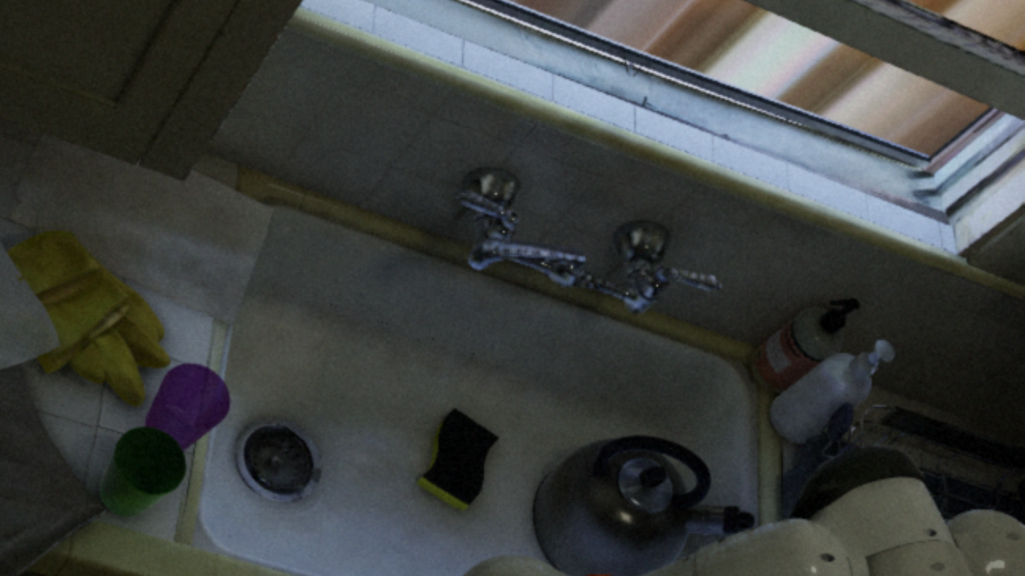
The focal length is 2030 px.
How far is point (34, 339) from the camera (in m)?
2.117
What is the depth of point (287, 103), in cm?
231.5
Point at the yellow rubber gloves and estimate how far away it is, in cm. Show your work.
Pixel: (71, 276)
Edge pixels: (9, 257), (142, 378)
Size in pixels = sqrt((142 - 9)**2 + (378 - 257)**2) = 180 px
True size ~ 19.0 cm
Depth = focal length * true size / size in pixels = 2030 * 19.0 / 180 = 214.3 cm
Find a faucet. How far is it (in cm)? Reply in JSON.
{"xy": [636, 307], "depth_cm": 241.4}
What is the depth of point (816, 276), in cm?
251.6
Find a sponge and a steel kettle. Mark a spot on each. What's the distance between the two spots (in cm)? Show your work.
Sponge: at (465, 442), depth ~ 256.7 cm
Steel kettle: at (606, 529), depth ~ 248.6 cm
Offset across the image ~ 19.9 cm
Depth offset = 256.7 - 248.6 = 8.1 cm
Straight-line distance = sqrt(offset across the image**2 + depth offset**2) = sqrt(19.9**2 + 8.1**2) = 21.5 cm
